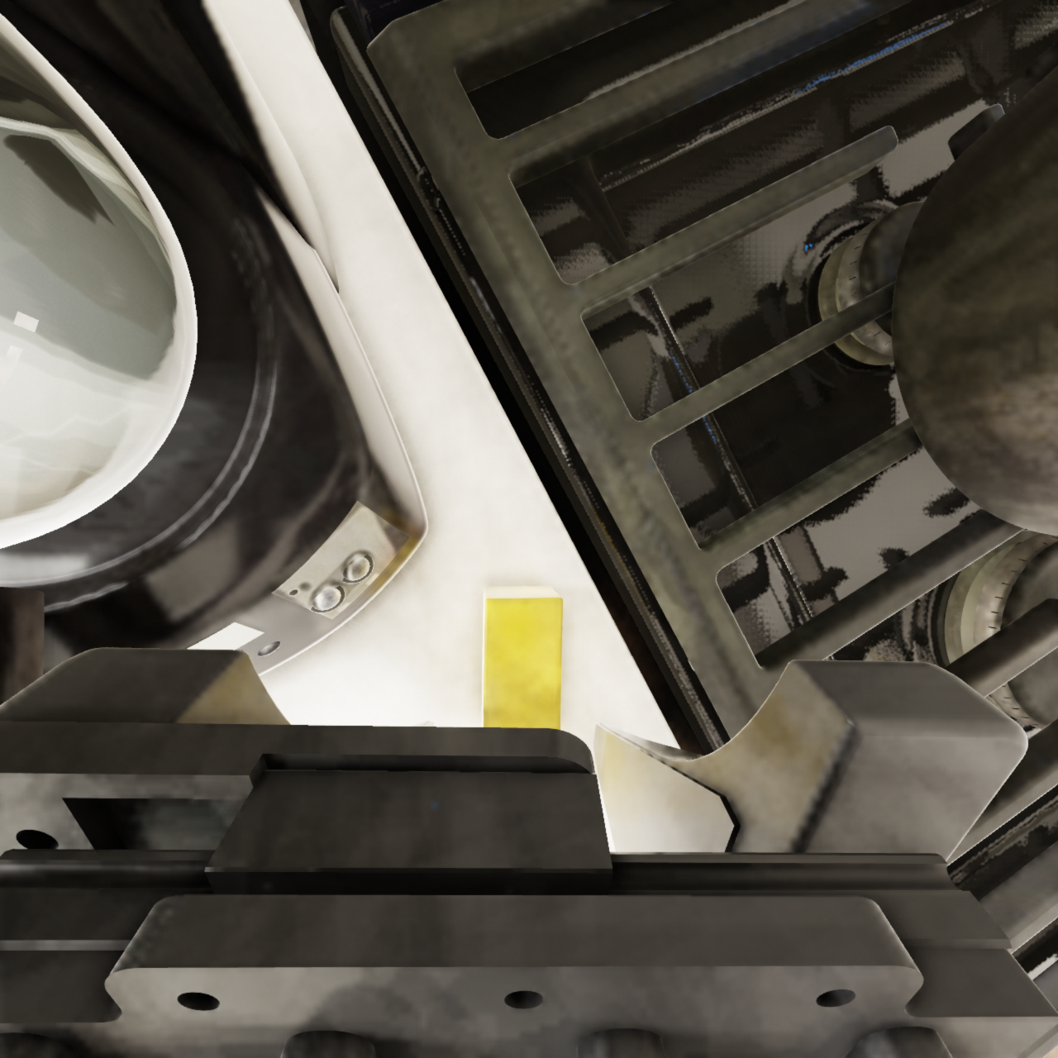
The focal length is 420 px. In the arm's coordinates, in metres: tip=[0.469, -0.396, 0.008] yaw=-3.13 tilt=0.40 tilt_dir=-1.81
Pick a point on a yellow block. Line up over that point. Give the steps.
Yellow block: pixel (507, 675)
Where the gripper would land: (509, 701)
Offset right in the picture ≈ -0.003 m
Offset up in the picture ≈ 0.021 m
Picture right, in the arm's axes = (cos(yaw), sin(yaw)) = (cos(-3.13), sin(-3.13)) = (-1.000, -0.012)
Picture up, in the arm's axes = (-sin(yaw), cos(yaw)) = (0.012, -1.000)
Move = offset right × picture right + offset up × picture up = -0.003 × (-1.000, -0.012) + 0.021 × (0.012, -1.000) = (0.003, -0.021) m
Target = tip + move = (0.469, -0.396) + (0.003, -0.021) = (0.472, -0.417) m
Length of the move = √(0.003² + (-0.021)²) = 0.021 m
Lined up before the move (within 0.02 m)? 0.021 ≥ 0.02, so no
